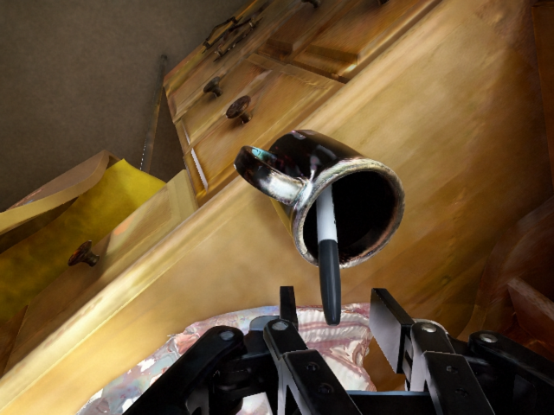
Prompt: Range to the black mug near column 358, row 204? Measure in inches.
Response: Approx. 9.6 in.

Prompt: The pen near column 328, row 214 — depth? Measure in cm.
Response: Approx. 21.1 cm.

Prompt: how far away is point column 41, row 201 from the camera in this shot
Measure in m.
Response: Approx. 0.258 m.

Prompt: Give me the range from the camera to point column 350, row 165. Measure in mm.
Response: Approx. 180 mm.

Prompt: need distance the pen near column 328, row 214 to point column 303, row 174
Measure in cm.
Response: Approx. 3.3 cm.

